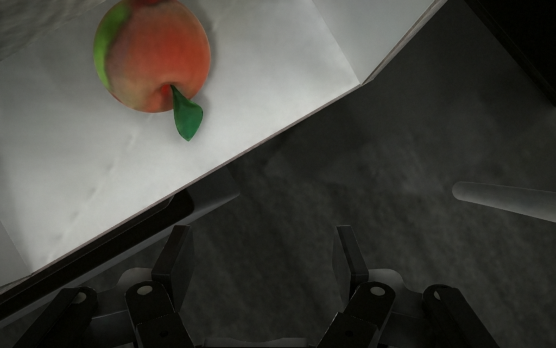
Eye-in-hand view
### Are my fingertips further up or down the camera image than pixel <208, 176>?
Down.

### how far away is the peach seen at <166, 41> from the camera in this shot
Around 0.277 metres.

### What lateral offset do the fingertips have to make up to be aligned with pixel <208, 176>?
0.081 metres left.

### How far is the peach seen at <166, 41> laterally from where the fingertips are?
0.061 metres left.

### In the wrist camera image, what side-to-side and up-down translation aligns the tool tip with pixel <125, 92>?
0.090 metres left; 0.038 metres up.

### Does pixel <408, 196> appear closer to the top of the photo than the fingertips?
Yes.

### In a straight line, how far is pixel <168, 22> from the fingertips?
Around 0.154 metres.

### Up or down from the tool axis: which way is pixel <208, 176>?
Down.

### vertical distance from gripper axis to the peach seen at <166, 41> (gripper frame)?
0.069 metres up.

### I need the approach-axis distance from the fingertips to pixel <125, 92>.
Around 0.111 metres.

